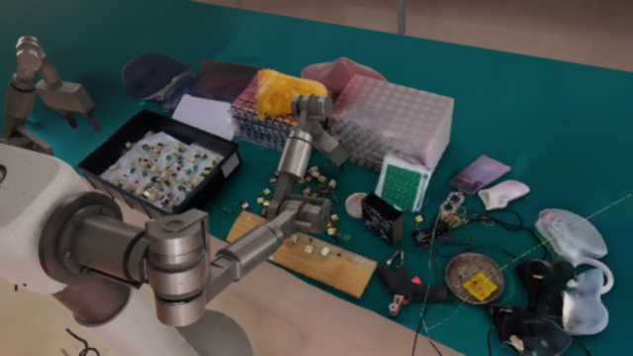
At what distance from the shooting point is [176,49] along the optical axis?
2.193 meters

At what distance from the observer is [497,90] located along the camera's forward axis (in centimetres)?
168.4

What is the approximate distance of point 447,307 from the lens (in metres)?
1.161

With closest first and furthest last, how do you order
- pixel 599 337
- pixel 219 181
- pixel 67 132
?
pixel 599 337 → pixel 219 181 → pixel 67 132

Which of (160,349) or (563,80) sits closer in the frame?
(160,349)

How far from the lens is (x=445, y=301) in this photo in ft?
3.846

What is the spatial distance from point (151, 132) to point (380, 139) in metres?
0.931

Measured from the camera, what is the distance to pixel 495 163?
144.1cm

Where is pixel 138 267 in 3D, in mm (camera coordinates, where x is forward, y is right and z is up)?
(753, -295, -149)

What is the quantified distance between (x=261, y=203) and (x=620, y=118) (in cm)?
122.3

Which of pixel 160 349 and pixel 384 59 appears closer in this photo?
pixel 160 349

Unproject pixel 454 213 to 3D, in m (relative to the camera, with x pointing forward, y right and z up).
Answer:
(1.340, 0.407, -0.104)

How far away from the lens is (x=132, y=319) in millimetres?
1182

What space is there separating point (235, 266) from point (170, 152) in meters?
0.899

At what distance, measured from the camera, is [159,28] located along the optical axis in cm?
236.2

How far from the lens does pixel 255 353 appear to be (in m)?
1.703

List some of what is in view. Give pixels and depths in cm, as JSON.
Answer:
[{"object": "black fan", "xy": [386, 215], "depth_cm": 123.7}, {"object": "round metal tray", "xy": [475, 263], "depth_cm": 122.8}, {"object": "wooden plank", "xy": [333, 270], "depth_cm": 126.6}, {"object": "black bin", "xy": [150, 119], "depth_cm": 174.2}]

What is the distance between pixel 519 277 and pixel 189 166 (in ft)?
3.622
